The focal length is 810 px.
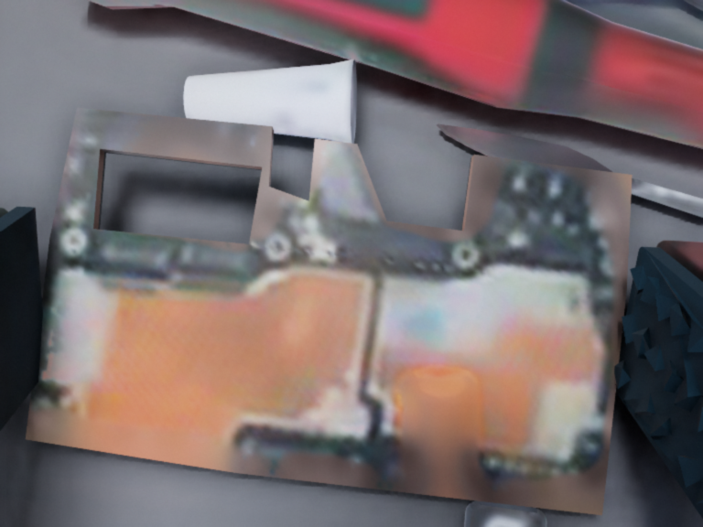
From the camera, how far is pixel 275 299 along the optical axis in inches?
3.71

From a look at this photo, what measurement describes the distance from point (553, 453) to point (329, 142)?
0.045 metres

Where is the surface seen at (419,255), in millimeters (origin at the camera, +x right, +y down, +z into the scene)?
(8, -1, 95)

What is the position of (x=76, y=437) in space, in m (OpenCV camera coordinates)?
(-0.032, 0.020, 0.093)

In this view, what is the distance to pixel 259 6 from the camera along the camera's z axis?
106mm

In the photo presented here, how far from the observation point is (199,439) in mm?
93

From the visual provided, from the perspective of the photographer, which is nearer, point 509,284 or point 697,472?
point 697,472

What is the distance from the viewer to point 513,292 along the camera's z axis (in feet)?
0.312

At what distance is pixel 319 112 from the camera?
0.104 metres

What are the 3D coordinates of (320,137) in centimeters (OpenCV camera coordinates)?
(-0.4, -1.7, 10.8)

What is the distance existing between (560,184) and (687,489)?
3.7cm

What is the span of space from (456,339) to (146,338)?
3.6 centimetres

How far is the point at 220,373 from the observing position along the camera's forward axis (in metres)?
0.094

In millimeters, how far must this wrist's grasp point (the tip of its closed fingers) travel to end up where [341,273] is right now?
4

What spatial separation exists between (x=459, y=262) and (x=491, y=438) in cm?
2.1

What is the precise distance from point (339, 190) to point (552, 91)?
32mm

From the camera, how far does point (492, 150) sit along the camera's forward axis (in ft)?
0.364

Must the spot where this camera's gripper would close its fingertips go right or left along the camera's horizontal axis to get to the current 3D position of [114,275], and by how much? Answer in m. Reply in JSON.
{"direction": "left", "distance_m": 0.025}

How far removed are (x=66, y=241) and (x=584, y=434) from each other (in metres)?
0.064

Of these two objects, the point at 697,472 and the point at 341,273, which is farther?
the point at 341,273

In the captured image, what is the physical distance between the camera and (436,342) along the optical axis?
94mm

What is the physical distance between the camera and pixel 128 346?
0.094 metres

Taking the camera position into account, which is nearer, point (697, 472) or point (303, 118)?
point (697, 472)

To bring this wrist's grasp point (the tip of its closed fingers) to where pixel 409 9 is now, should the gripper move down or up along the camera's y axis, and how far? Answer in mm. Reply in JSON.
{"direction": "up", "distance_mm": 37}

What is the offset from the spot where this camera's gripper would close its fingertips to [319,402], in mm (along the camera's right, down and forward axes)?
(-1, 11, 0)
